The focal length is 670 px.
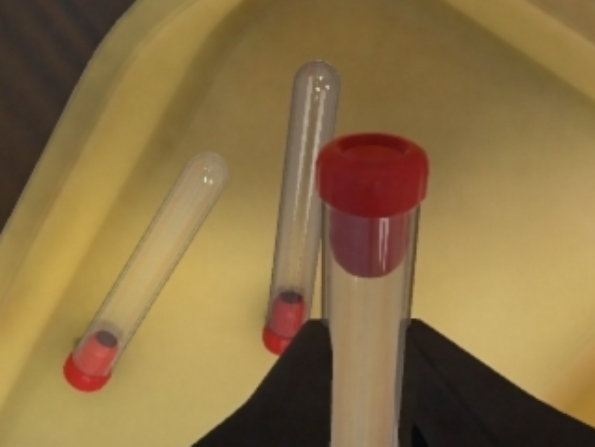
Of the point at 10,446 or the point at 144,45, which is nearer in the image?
the point at 144,45

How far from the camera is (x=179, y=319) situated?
19.8cm

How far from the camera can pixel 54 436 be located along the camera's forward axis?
0.220 meters

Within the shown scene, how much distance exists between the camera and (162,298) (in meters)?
0.195

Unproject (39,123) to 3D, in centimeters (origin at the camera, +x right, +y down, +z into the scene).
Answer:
(-6.7, -2.6, 17.5)

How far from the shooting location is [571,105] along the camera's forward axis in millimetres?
163

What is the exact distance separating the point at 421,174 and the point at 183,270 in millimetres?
125

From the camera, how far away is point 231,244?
0.610 ft

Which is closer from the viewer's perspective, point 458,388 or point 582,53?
point 458,388

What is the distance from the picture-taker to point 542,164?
17.2 cm

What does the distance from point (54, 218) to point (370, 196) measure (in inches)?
2.72

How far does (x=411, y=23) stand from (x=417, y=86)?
0.015 meters

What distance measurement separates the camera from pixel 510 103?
165 millimetres

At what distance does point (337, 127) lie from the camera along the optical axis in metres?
0.170

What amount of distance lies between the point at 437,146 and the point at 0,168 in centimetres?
11.6

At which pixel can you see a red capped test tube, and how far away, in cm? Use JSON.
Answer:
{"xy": [97, 343], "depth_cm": 18.7}

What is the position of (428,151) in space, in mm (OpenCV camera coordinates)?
(34, -18, 172)
